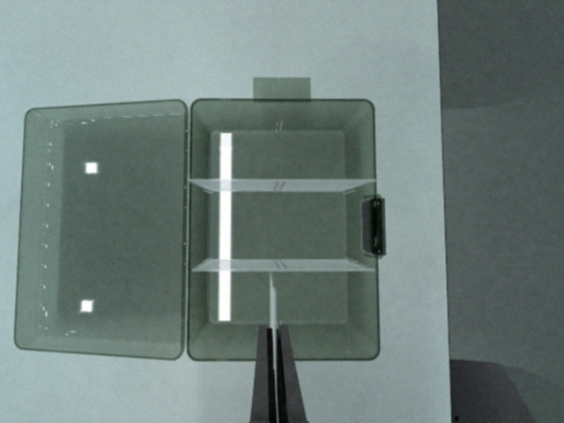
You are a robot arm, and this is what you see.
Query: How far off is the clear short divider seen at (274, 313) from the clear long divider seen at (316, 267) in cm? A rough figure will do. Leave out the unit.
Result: 5
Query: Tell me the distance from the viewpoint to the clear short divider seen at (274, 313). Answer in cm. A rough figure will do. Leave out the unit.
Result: 10
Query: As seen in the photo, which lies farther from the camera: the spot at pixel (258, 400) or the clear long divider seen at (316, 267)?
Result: clear long divider seen at (316, 267)
